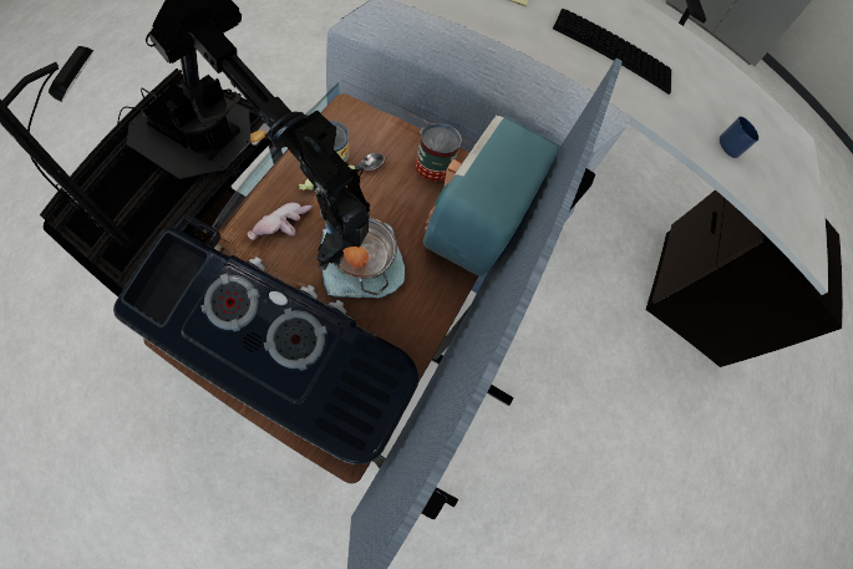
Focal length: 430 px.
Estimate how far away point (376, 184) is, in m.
0.702
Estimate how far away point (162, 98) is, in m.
0.703
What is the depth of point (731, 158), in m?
0.815
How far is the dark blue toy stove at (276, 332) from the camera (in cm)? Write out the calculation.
True size ≈ 17.7 cm
Edge pixels: (234, 398), (304, 291)
Apparent size = √((304 - 234)² + (398 - 291)²) = 128 px
Depth = focal length × true size / apparent size = 430 × 17.7 / 128 = 59.5 cm
